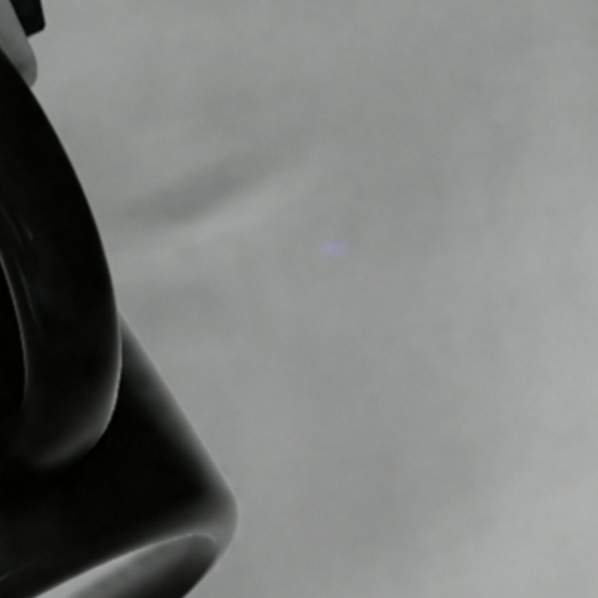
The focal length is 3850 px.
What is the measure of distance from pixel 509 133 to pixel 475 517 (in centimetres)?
14.2

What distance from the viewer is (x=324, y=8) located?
857 mm

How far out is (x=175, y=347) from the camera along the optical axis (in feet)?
2.415

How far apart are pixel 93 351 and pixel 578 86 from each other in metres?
0.343

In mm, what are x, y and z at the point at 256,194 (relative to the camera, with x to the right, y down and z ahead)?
(-9, -21, 786)

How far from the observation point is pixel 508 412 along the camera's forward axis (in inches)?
27.96

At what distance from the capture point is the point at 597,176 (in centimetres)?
78.5

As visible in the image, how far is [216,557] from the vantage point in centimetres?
55.7

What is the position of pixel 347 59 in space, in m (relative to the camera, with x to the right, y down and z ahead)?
(0.010, -0.052, 0.835)

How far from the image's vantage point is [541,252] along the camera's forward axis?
760 mm

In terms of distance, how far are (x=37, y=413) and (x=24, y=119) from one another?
0.124 ft

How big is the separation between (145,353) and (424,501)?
0.487 ft

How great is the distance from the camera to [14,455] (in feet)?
1.641

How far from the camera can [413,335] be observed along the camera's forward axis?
2.413ft

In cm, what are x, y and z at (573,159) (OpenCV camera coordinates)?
(5.6, -2.9, 79.1)

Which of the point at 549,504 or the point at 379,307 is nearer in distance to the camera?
the point at 549,504

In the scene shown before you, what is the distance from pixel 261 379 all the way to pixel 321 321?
2.3 cm

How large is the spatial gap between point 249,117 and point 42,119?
0.325m

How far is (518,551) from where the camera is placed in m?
0.672
